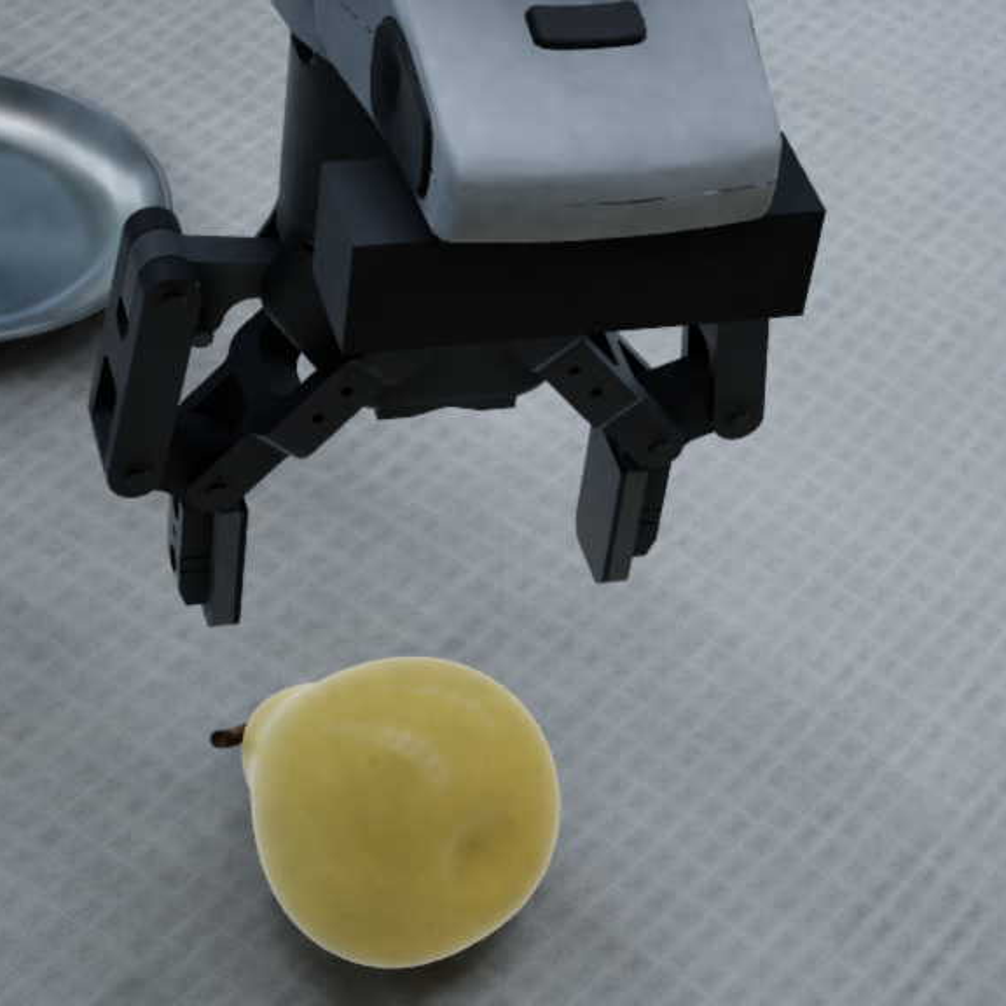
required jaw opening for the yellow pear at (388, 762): 7.4 centimetres
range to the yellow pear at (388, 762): 73.5 centimetres
